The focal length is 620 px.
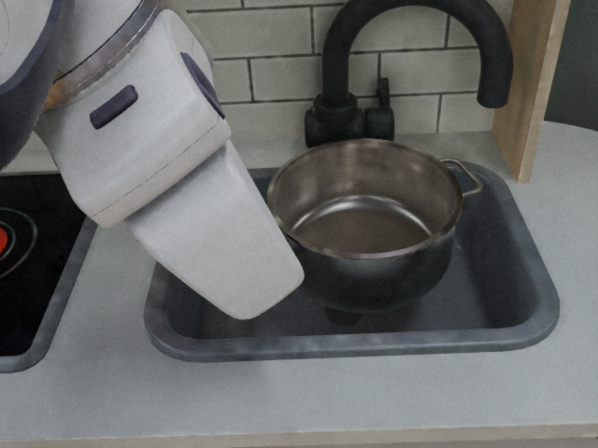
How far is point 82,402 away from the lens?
32.6cm

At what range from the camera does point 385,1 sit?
0.402 meters

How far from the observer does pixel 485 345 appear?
338 mm

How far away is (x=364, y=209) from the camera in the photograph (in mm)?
460

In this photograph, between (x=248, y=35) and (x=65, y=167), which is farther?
(x=248, y=35)

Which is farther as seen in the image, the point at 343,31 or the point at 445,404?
the point at 343,31

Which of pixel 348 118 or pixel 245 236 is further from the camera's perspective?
pixel 348 118

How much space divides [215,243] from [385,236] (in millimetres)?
210

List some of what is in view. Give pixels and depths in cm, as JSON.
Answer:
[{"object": "silver metal pot", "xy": [347, 219], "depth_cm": 45.3}, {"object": "tap lever", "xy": [374, 130], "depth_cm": 46.7}, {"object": "faucet", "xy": [491, 63], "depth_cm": 40.9}]

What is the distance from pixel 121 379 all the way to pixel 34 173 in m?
0.231

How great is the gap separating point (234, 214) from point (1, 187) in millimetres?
311

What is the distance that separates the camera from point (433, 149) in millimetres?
502

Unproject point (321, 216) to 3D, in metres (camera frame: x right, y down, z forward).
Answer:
(0.017, -0.006, 0.456)

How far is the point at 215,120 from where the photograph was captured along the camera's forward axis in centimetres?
23.1

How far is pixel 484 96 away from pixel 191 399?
27.4 cm

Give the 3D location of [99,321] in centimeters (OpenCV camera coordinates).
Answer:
(-11.9, 5.8, 37.1)

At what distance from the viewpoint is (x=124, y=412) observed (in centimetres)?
32.0

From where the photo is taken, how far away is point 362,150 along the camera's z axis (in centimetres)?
43.8
